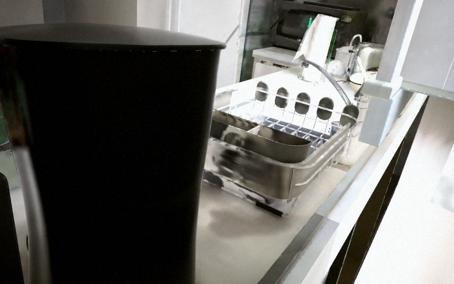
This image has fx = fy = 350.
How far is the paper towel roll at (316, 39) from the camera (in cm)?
167.5
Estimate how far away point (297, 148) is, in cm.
55.7
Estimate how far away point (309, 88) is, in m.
1.454
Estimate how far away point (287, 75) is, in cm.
170.4
